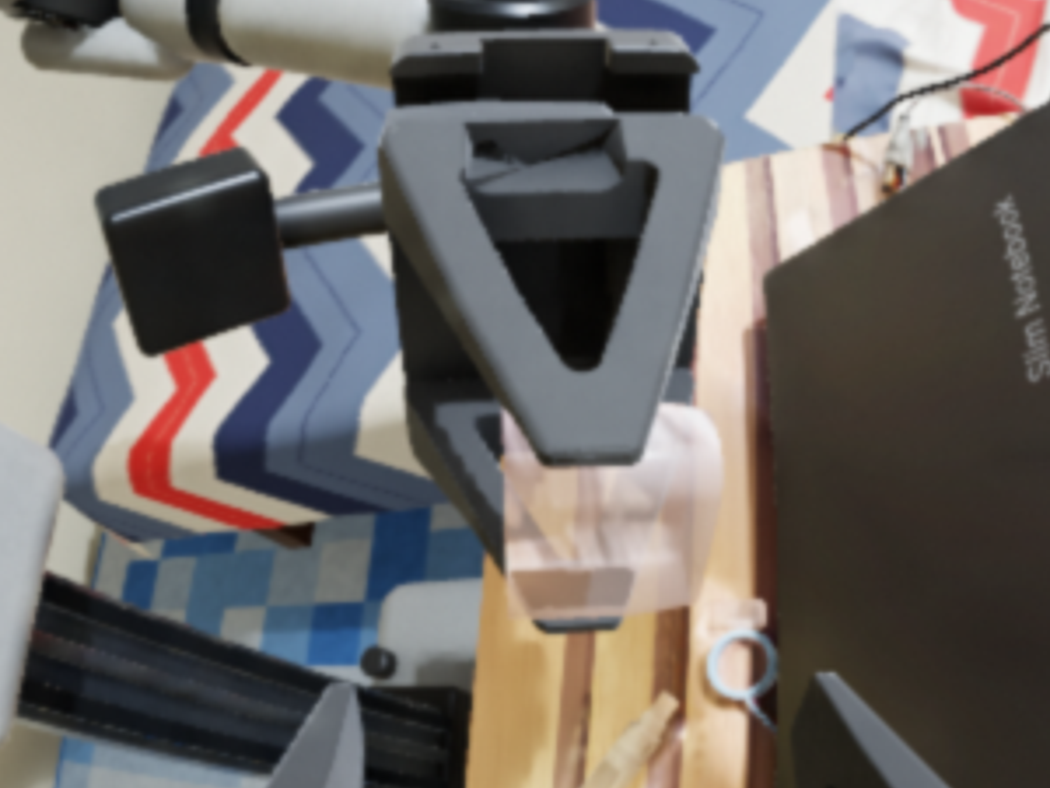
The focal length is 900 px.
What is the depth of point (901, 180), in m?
0.358
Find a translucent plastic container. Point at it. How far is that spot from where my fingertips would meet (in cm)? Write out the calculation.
Where the fingertips would meet: pixel (585, 710), depth: about 11.8 cm
Translucent plastic container: pixel (582, 551), depth: about 13.6 cm
Ahead = object depth - fingertip depth = 13.6 - 11.8 = 1.8 cm
Right of the fingertips: about 0.1 cm
Down from the fingertips: about -1.9 cm
Distance = sqrt(ahead^2 + right^2 + down^2) = sqrt(1.8^2 + 0.1^2 + (-1.9)^2) = 2.6 cm
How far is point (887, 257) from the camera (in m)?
0.297
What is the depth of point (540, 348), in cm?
13.7
